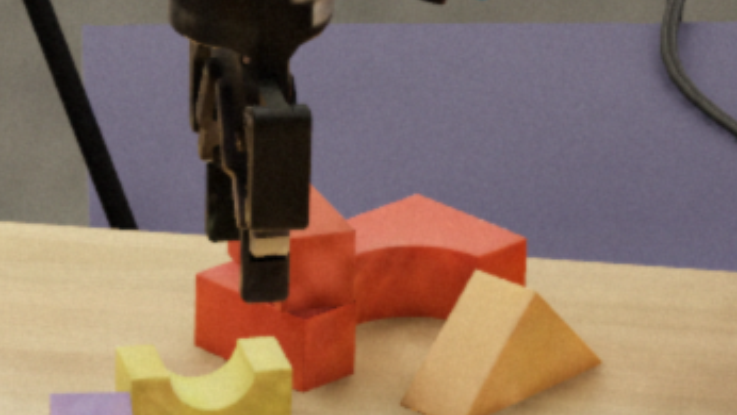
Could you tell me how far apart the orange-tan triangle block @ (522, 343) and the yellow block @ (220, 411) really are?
0.5 ft
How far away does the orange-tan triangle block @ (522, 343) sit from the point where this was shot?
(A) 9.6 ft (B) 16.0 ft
A
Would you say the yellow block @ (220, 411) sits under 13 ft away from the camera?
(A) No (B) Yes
B
